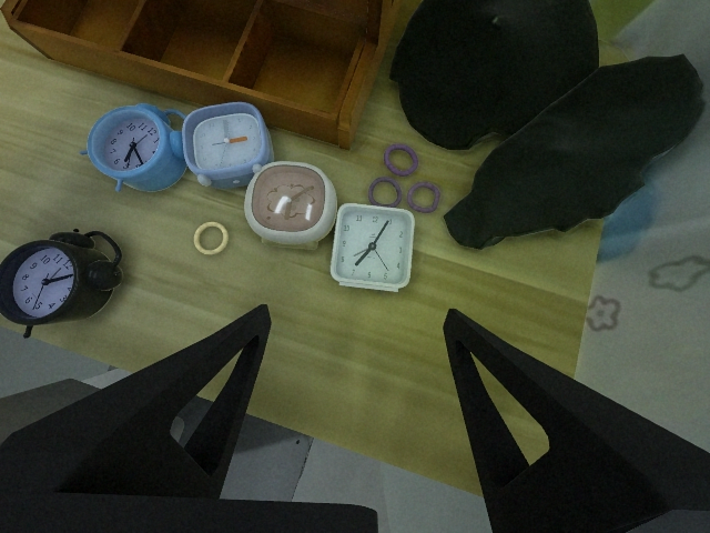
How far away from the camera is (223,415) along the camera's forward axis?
0.09 m

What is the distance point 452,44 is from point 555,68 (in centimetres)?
13.6

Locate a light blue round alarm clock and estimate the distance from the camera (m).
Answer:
(135, 130), 0.253 m

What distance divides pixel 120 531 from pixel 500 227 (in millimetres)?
306

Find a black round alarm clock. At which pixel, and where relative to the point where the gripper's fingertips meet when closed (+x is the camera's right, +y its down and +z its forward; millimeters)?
[54, 283], offset (-304, -7, 115)

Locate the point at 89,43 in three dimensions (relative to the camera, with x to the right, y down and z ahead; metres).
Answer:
(-0.303, -0.253, 0.260)

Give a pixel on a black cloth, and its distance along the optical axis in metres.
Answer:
[649, 113], 0.234 metres

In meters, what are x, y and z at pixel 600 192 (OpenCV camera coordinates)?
(0.248, -0.075, 0.231)

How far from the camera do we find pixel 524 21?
24.0 centimetres

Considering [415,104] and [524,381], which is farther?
[415,104]

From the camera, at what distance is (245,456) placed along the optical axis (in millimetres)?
517

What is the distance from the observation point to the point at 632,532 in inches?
1.71

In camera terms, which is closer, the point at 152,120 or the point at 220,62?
the point at 152,120

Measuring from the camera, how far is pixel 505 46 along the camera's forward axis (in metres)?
0.23

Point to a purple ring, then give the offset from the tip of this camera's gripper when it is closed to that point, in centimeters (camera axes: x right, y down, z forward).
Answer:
[375,182], offset (2.4, -12.8, 16.6)

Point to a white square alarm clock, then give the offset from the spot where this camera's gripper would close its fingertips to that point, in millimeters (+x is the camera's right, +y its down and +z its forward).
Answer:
(365,240), offset (10, -52, 127)

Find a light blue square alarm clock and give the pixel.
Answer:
[232,127]

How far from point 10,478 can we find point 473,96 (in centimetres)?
35.6

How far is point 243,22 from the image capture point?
12.01 inches

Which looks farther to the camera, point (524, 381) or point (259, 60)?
point (259, 60)

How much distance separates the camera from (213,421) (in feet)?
0.29

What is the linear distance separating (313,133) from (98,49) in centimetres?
25.4

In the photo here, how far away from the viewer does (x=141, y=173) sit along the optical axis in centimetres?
24.7
